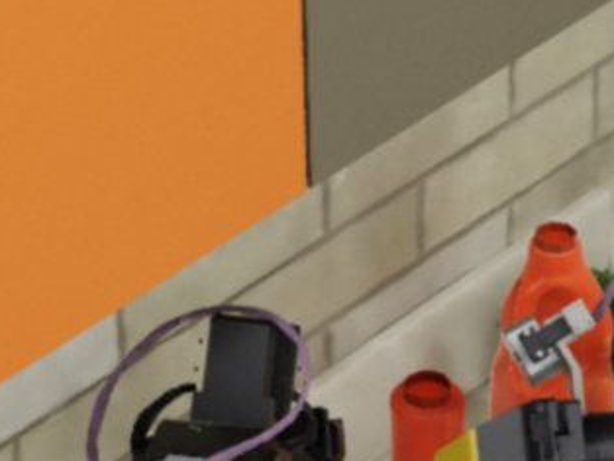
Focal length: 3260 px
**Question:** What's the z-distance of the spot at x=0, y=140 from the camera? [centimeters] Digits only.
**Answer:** 143

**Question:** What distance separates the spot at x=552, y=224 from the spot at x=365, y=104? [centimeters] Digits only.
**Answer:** 70

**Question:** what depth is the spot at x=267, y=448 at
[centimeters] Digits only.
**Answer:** 192

